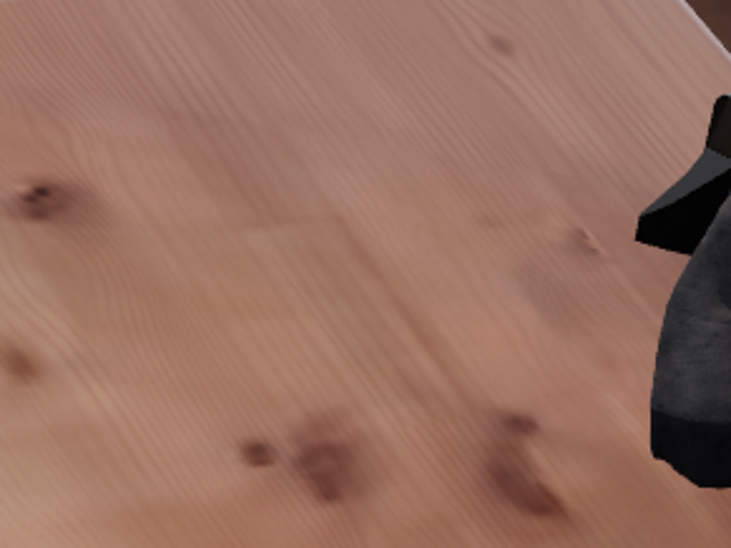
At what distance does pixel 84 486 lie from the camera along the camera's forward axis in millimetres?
1925

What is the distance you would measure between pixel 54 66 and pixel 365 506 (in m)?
0.308

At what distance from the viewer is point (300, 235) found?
2.067 metres

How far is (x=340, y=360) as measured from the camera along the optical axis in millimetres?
2004

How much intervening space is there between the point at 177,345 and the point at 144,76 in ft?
0.607

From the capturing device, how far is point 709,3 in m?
3.550

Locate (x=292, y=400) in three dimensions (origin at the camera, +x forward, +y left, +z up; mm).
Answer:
(1980, 29, -51)

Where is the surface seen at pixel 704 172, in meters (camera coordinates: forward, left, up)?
(1.785, -0.124, 0.037)

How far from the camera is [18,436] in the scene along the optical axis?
6.381 ft

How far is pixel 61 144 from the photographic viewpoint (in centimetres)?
209.8

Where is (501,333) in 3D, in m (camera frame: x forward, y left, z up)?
(2.030, -0.056, -0.024)

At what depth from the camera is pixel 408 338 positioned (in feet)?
6.628

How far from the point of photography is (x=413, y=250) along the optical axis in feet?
6.782

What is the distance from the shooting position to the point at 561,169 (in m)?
2.123
